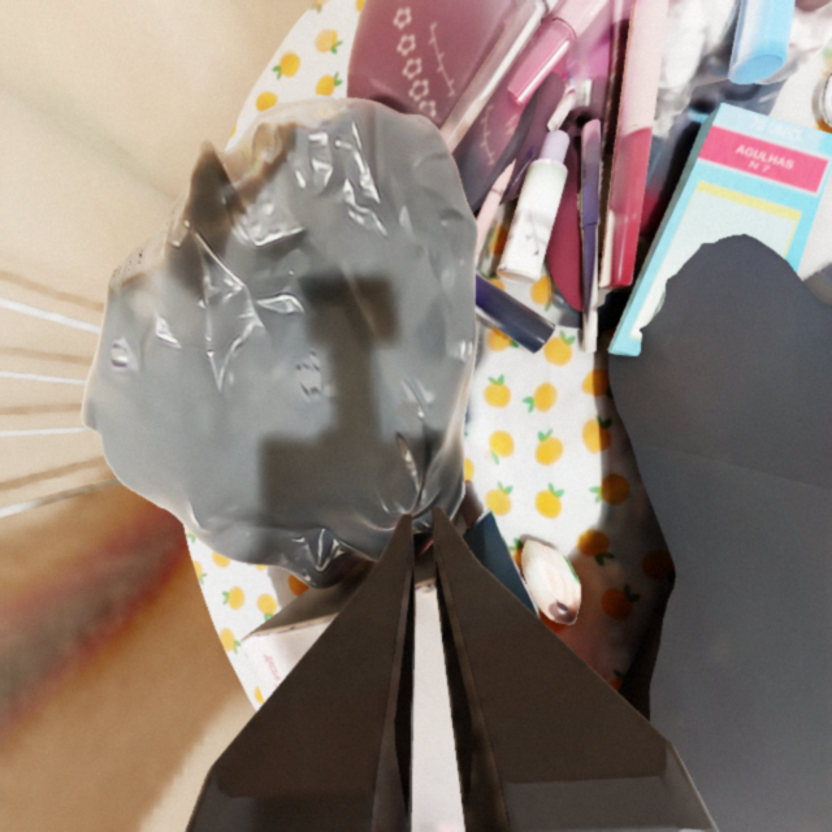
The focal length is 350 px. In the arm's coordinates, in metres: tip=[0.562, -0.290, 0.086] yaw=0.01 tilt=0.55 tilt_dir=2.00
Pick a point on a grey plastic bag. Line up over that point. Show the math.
Grey plastic bag: pixel (273, 380)
Where the gripper would land: (446, 493)
Offset right in the picture: about -0.100 m
Offset up in the picture: about 0.062 m
Picture right, in the arm's axes = (cos(yaw), sin(yaw)) = (cos(0.01), sin(0.01)) = (1.000, 0.010)
Picture up, in the arm's axes = (-sin(yaw), cos(yaw)) = (-0.010, 1.000)
Move = offset right * picture right + offset up * picture up = -0.100 * (1.000, 0.010) + 0.062 * (-0.010, 1.000) = (-0.101, 0.061) m
Goal = tip + move = (0.562, -0.290) + (-0.101, 0.061) = (0.461, -0.229) m
Length of the move = sqrt((-0.101)^2 + 0.061^2) = 0.118 m
Lined up before the move (within 0.02 m)? 0.118 >= 0.02, so no
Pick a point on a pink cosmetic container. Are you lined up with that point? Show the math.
Pink cosmetic container: pixel (520, 87)
Where the gripper would land: (446, 493)
Offset right in the picture: about 0.046 m
Offset up in the picture: about 0.215 m
Picture right, in the arm's axes = (cos(yaw), sin(yaw)) = (cos(0.01), sin(0.01)) = (1.000, 0.010)
Picture up, in the arm's axes = (-sin(yaw), cos(yaw)) = (-0.010, 1.000)
Move = offset right * picture right + offset up * picture up = 0.046 * (1.000, 0.010) + 0.215 * (-0.010, 1.000) = (0.044, 0.215) m
Goal = tip + move = (0.562, -0.290) + (0.044, 0.215) = (0.606, -0.075) m
Length of the move = sqrt(0.044^2 + 0.215^2) = 0.219 m
Lined up (within 0.02 m)? 0.219 >= 0.02, so no
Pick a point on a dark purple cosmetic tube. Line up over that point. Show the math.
Dark purple cosmetic tube: pixel (536, 333)
Where the gripper would land: (446, 493)
Offset right in the picture: about 0.049 m
Offset up in the picture: about 0.083 m
Picture right, in the arm's axes = (cos(yaw), sin(yaw)) = (cos(0.01), sin(0.01)) = (1.000, 0.010)
Picture up, in the arm's axes = (-sin(yaw), cos(yaw)) = (-0.010, 1.000)
Move = offset right * picture right + offset up * picture up = 0.049 * (1.000, 0.010) + 0.083 * (-0.010, 1.000) = (0.048, 0.083) m
Goal = tip + move = (0.562, -0.290) + (0.048, 0.083) = (0.610, -0.207) m
Length of the move = sqrt(0.048^2 + 0.083^2) = 0.096 m
Lined up before the move (within 0.02 m)? 0.096 >= 0.02, so no
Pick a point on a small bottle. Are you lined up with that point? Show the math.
Small bottle: pixel (546, 191)
Where the gripper would land: (446, 493)
Offset right in the picture: about 0.058 m
Offset up in the picture: about 0.159 m
Picture right, in the arm's axes = (cos(yaw), sin(yaw)) = (cos(0.01), sin(0.01)) = (1.000, 0.010)
Picture up, in the arm's axes = (-sin(yaw), cos(yaw)) = (-0.010, 1.000)
Move = offset right * picture right + offset up * picture up = 0.058 * (1.000, 0.010) + 0.159 * (-0.010, 1.000) = (0.056, 0.160) m
Goal = tip + move = (0.562, -0.290) + (0.056, 0.160) = (0.618, -0.130) m
Length of the move = sqrt(0.056^2 + 0.160^2) = 0.170 m
Lined up (within 0.02 m)? 0.170 >= 0.02, so no
